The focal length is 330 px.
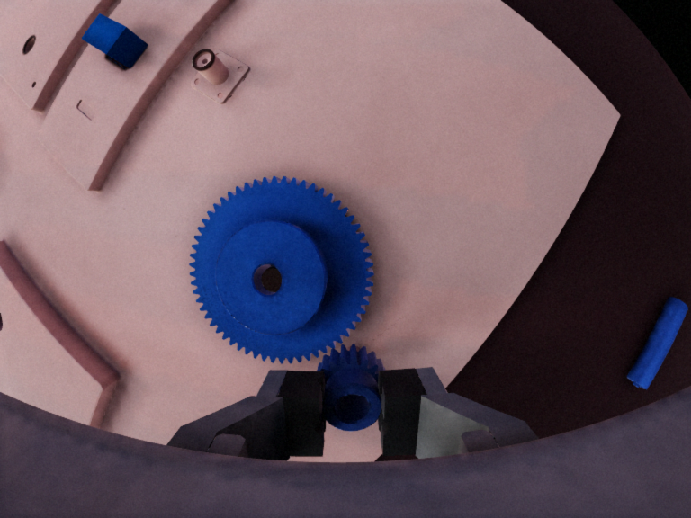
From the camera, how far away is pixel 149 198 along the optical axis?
0.11 metres

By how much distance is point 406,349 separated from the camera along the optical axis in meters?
0.12

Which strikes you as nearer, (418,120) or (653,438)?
(653,438)

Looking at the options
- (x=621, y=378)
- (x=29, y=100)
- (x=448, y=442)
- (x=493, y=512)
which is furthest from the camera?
(x=621, y=378)

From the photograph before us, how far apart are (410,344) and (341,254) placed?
43mm

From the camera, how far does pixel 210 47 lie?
0.10 m

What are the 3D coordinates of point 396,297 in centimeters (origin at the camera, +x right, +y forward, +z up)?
(1.8, 11.6, -1.3)

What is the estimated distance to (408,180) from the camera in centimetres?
11.1

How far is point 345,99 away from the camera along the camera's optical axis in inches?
4.24

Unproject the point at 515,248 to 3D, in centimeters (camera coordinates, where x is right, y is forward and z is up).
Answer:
(6.3, 11.4, 0.4)

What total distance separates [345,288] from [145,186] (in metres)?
0.09

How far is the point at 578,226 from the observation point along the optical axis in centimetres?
11.9

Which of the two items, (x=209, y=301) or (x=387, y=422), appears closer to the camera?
(x=387, y=422)

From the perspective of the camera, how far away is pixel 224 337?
0.355 ft

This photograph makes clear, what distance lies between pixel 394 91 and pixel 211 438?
115 millimetres

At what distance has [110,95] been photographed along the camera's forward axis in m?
0.10

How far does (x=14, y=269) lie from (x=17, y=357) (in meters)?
0.05

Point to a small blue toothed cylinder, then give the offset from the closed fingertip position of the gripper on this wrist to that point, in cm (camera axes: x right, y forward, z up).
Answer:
(355, 404), offset (0.1, 0.2, -0.5)

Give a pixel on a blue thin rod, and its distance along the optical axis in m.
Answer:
(643, 379), 0.114 m
